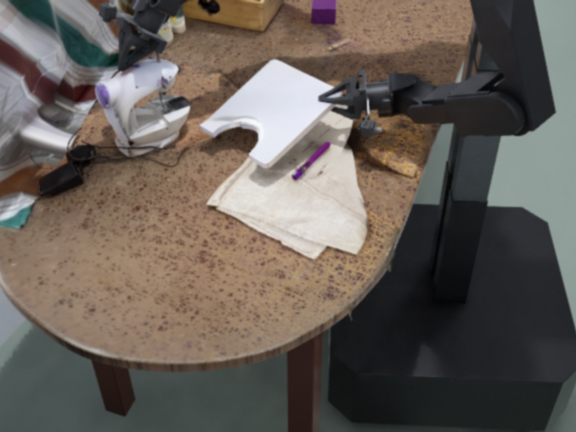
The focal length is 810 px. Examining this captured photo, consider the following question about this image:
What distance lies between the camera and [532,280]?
212.7cm

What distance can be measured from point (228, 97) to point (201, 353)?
0.733m

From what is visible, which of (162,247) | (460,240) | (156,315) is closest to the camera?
(156,315)

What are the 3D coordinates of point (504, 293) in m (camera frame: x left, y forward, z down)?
(-0.559, 2.095, 0.200)

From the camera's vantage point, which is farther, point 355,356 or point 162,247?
point 355,356

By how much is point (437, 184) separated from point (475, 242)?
2.853 ft

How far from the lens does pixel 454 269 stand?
1.986 metres

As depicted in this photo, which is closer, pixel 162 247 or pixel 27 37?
pixel 162 247

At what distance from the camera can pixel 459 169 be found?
1772 millimetres

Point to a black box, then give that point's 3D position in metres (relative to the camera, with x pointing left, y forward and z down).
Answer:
(51, 183), at (0.478, 1.627, -0.066)

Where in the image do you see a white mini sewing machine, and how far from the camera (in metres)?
[144,131], 1.692 metres

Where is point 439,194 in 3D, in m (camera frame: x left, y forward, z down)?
(-0.510, 2.732, -0.072)

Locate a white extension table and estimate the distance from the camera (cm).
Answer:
[278, 107], 169.8 cm

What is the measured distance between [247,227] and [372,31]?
2.558ft

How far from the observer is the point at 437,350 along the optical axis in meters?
1.964

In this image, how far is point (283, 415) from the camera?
2109 millimetres

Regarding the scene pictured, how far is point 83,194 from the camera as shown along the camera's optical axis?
163.2 centimetres

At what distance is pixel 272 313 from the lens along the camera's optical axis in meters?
1.403

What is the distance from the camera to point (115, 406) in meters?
2.084

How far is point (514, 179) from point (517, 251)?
64.0 centimetres
